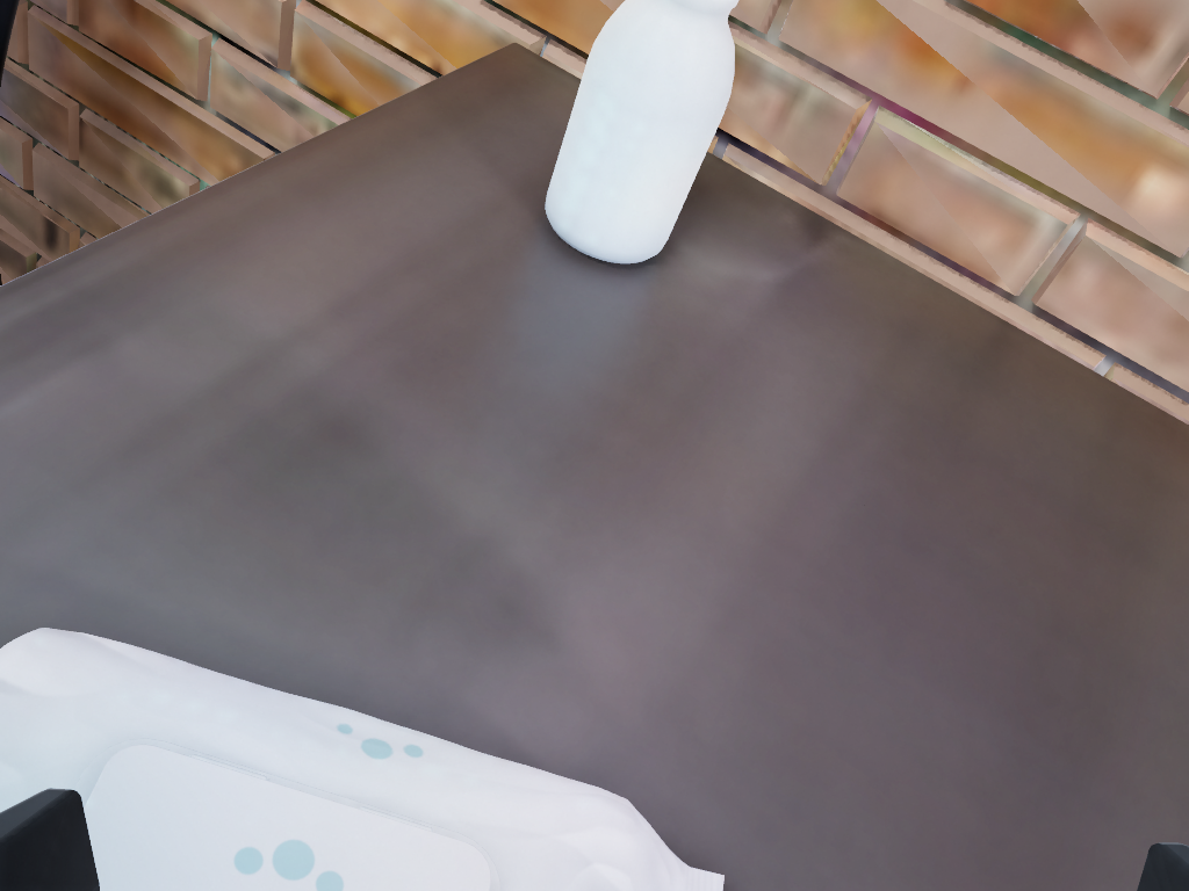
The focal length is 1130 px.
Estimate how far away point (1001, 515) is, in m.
0.489
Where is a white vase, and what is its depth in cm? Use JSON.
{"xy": [629, 75], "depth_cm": 46.8}
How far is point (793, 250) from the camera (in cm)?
59.3
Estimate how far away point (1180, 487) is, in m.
0.546
